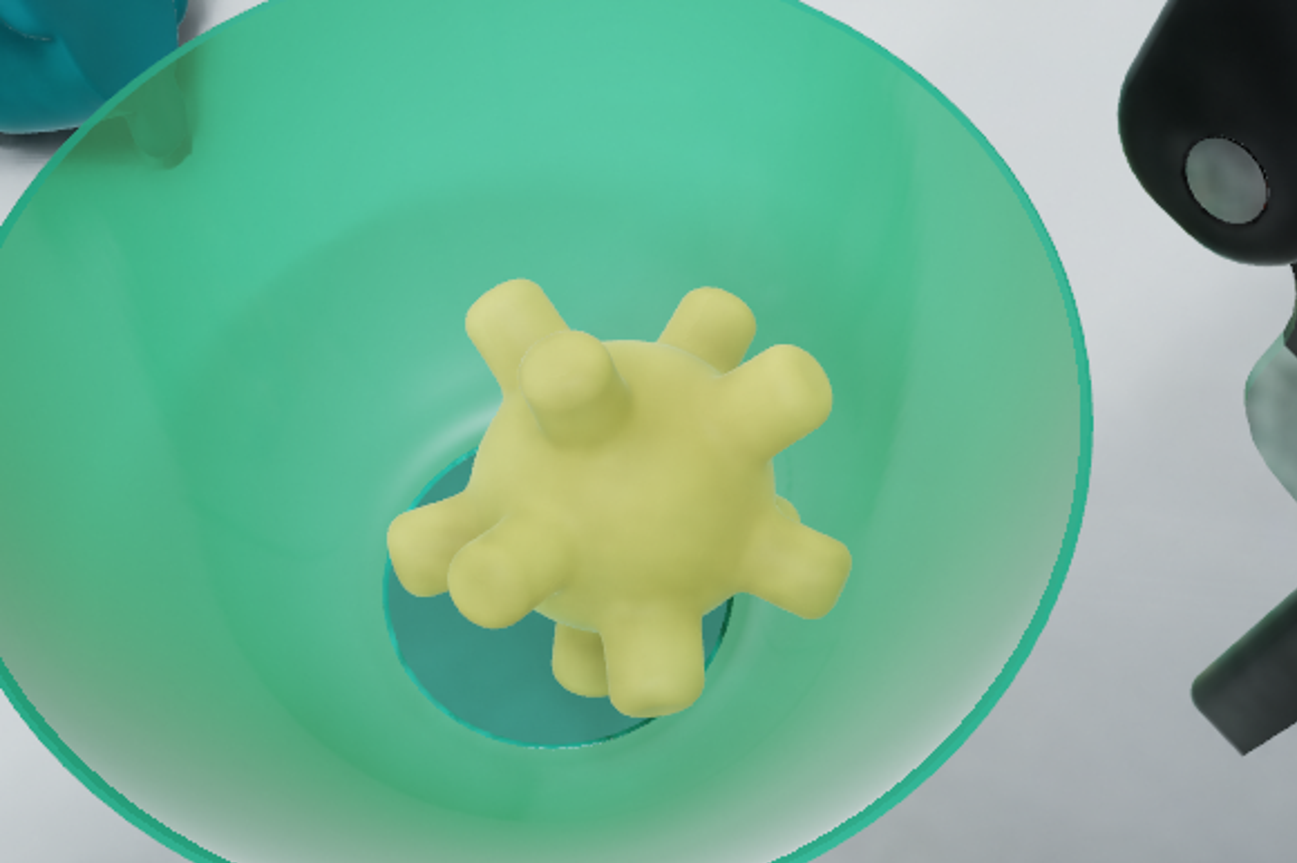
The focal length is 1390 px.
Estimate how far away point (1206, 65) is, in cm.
7.0
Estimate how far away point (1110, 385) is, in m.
0.28
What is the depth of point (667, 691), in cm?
20.6
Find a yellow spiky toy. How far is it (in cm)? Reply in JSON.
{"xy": [625, 504], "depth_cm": 20.4}
